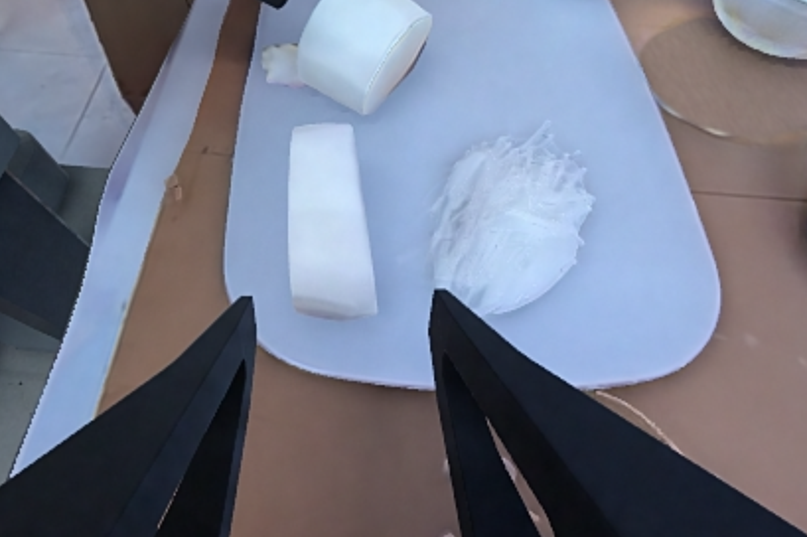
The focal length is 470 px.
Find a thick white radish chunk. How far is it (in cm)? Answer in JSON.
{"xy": [320, 247], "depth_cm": 14.8}
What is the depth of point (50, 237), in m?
0.52
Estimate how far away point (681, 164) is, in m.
0.23
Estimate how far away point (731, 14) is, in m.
0.26
